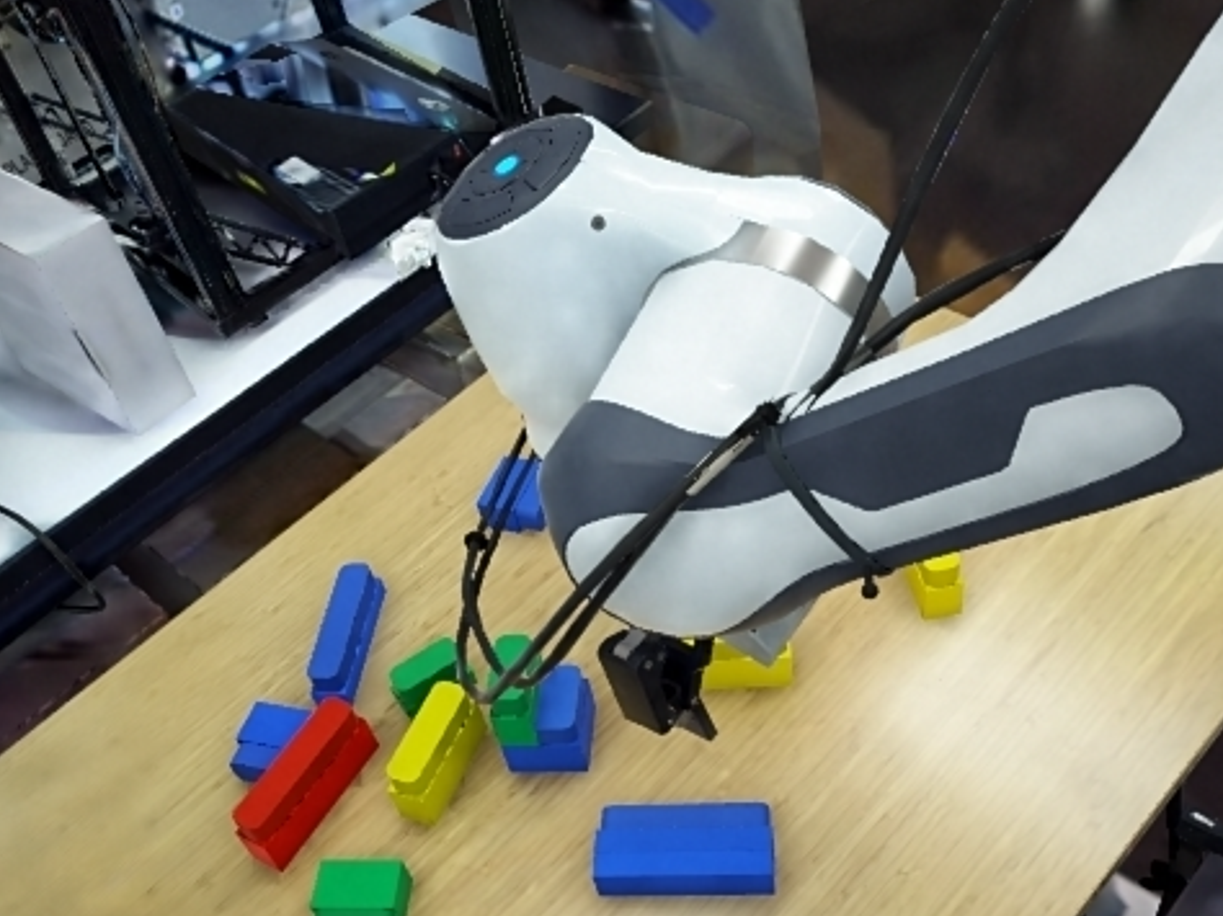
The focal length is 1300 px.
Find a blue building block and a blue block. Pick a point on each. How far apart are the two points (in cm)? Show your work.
Blue building block: at (752, 873), depth: about 90.1 cm
Blue block: at (744, 837), depth: about 92.0 cm
Gap across the image: about 2.2 cm
Depth gap = 92.0 - 90.1 = 1.9 cm
Total distance = sqrt(gap across the image^2 + depth gap^2) = sqrt(2.2^2 + 1.9^2) = 2.9 cm
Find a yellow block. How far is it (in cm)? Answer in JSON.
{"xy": [432, 785], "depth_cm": 98.4}
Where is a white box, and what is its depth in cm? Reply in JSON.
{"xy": [73, 344], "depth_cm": 119.5}
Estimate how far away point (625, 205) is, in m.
0.47
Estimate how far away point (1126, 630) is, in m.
1.02
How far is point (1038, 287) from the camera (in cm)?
33.4
